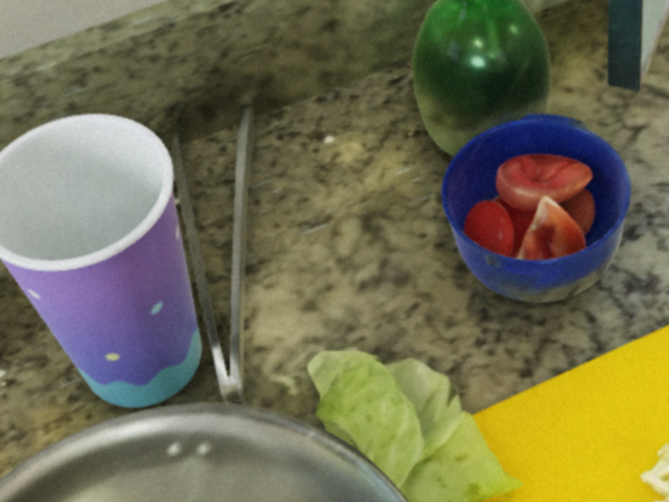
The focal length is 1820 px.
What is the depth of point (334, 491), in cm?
91.8
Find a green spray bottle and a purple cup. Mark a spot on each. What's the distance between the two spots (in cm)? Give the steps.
Green spray bottle: at (466, 92), depth ≈ 109.6 cm
Purple cup: at (89, 201), depth ≈ 102.2 cm
Gap in the image plane ≈ 22.1 cm
Depth gap = 109.6 - 102.2 = 7.4 cm
Straight-line distance = √(gap in the image plane² + depth gap²) = √(22.1² + 7.4²) = 23.3 cm
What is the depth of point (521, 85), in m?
1.102
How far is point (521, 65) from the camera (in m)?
1.097
